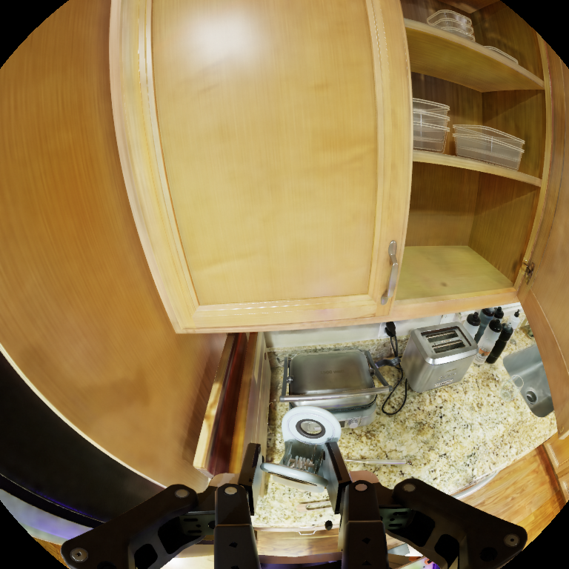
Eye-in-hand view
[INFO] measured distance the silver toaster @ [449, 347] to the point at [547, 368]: 54.7 centimeters
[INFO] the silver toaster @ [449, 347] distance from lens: 77.7 centimeters
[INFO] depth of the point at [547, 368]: 25.2 centimeters
